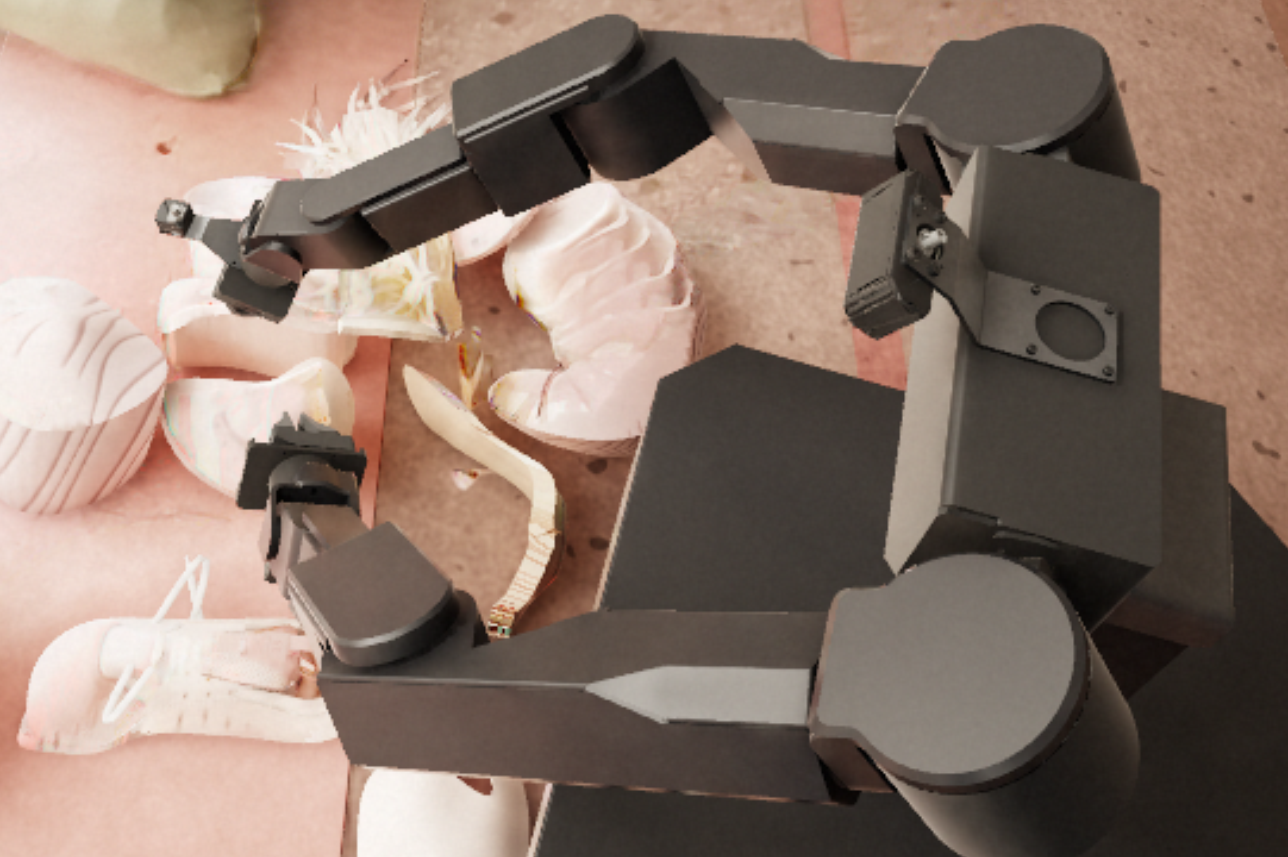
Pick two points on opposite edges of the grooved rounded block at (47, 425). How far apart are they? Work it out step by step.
Real span ≈ 22.2 cm
Edge pixels: (19, 511), (91, 293)
Span in the image = √((91 − 19)² + (511 − 293)²) = 230 px
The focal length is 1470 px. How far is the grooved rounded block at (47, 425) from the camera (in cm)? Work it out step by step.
Depth = focal length × real span ÷ span in the image = 1470 × 22.2 ÷ 230 = 141.9 cm
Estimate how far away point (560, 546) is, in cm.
143.3
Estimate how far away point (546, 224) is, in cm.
164.0
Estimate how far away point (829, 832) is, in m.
1.124
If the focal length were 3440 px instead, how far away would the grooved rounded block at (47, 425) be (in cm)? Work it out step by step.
Depth = focal length × real span ÷ span in the image = 3440 × 22.2 ÷ 230 = 332.0 cm
